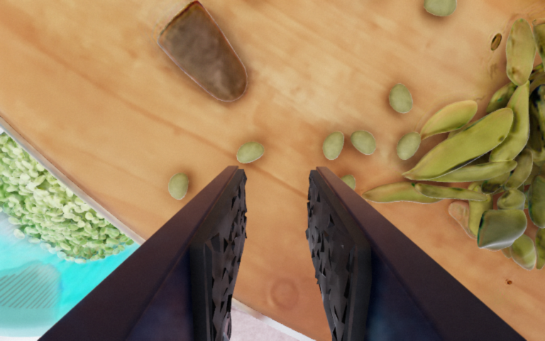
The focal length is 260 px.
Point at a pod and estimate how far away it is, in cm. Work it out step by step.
Location: (513, 141)
Endpoints: (504, 161), (530, 85)
Apparent size = sqrt((530 - 504)**2 + (161 - 85)**2) = 80 px
Real size ~ 3.2 cm
Distance from the camera = focal length * real size / apparent size = 260 * 3.2 / 80 = 10.4 cm
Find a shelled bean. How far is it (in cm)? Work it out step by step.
Location: (176, 191)
Endpoints: (178, 172), (178, 199)
Apparent size = 199 - 172 = 27 px
Real size ~ 1.3 cm
Distance from the camera = focal length * real size / apparent size = 260 * 1.3 / 27 = 12.5 cm
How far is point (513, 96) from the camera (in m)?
0.109
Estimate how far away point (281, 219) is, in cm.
13.8
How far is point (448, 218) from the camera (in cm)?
13.7
